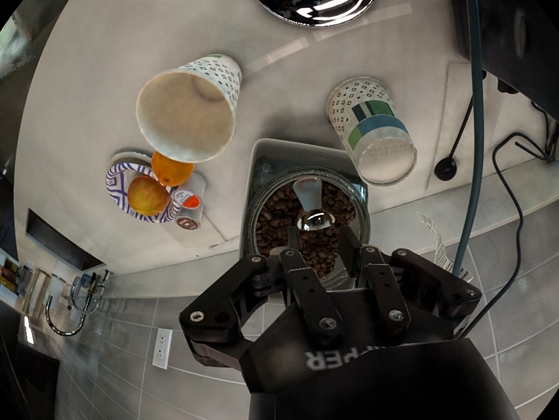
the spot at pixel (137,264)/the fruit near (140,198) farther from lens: the spot at pixel (137,264)
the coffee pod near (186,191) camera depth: 324 mm
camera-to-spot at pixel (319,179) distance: 198 mm
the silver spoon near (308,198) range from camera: 230 mm
